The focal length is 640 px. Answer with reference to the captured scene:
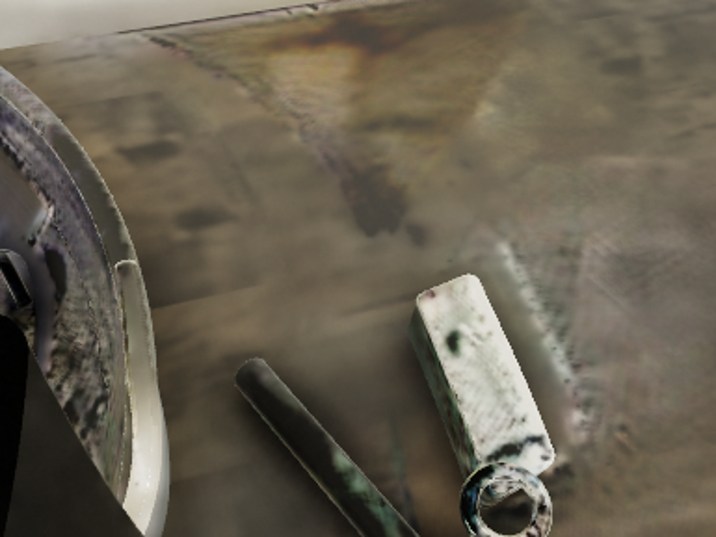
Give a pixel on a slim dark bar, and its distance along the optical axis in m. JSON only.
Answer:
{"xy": [259, 381], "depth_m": 0.166}

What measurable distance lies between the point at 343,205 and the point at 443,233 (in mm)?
35

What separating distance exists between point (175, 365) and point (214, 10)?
15.8 centimetres

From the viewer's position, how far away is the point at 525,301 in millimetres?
201

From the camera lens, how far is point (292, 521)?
0.159 metres

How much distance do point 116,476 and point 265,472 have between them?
4.5 cm

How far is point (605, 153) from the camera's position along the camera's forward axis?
23.9 centimetres

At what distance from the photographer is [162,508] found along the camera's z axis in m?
0.121

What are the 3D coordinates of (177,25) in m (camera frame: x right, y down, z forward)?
(-0.073, -0.097, 0.259)

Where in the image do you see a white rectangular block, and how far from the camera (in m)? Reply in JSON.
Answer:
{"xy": [478, 406], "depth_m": 0.159}

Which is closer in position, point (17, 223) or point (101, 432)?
point (101, 432)

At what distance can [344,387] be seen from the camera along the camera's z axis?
0.181m

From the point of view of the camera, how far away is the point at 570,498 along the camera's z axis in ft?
0.555

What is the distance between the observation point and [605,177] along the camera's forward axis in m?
0.233

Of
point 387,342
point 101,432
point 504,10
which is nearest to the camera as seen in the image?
point 101,432

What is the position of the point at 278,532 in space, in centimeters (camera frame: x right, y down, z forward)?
(-2.0, 6.7, 15.8)

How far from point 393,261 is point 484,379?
0.185ft

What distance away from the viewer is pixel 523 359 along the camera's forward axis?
190 mm

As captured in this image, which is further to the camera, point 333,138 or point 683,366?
point 333,138
